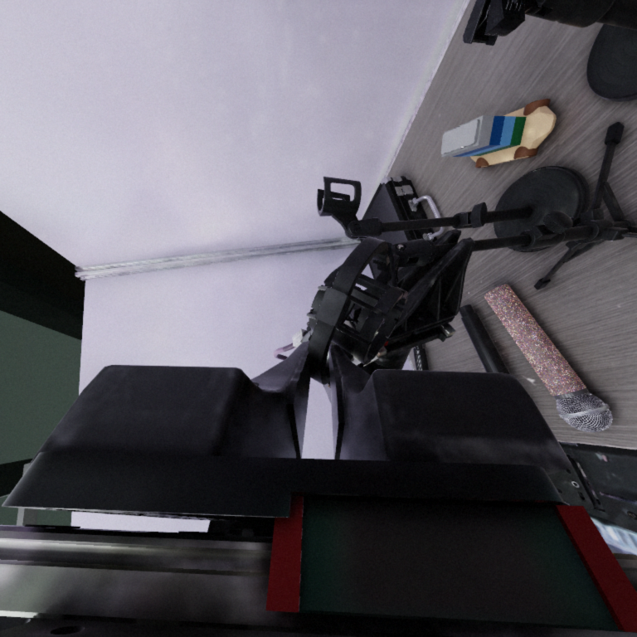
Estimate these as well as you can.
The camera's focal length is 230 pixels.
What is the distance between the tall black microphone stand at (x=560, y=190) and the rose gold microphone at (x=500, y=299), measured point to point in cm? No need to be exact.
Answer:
16cm
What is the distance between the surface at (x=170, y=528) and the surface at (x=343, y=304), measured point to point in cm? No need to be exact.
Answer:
77cm
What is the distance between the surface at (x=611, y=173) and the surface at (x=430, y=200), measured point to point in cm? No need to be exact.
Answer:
28cm
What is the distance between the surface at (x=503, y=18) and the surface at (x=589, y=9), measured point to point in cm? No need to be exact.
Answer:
9cm
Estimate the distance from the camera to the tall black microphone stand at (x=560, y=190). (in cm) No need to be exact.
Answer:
31cm
